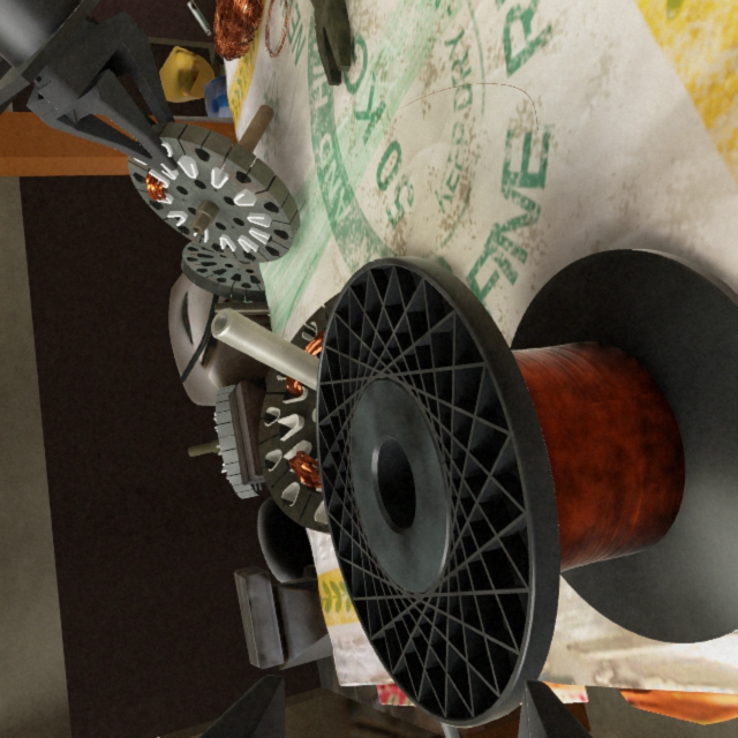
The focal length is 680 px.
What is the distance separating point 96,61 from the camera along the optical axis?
0.39 metres

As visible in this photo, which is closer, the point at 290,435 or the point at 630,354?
the point at 630,354

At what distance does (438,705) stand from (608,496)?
0.232 ft

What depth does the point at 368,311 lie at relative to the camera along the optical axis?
0.623 feet

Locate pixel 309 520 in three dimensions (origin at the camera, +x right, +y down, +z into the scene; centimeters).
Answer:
(-2.6, 6.6, 29.5)

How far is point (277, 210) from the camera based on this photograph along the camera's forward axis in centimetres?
45.7

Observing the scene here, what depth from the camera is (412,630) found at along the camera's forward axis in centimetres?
18.4

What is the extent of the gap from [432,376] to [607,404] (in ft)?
0.16

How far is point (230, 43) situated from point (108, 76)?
0.613ft

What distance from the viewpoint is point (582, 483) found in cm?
16.8

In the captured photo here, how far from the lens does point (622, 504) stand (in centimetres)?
17.5

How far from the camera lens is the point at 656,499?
180 millimetres

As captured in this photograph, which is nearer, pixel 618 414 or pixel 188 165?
pixel 618 414

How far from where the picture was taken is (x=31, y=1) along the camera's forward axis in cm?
36.3

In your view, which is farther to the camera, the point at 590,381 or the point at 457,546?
the point at 590,381

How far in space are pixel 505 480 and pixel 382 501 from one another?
6.2cm

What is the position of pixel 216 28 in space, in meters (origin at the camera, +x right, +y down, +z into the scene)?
(-0.123, -0.275, 0.548)
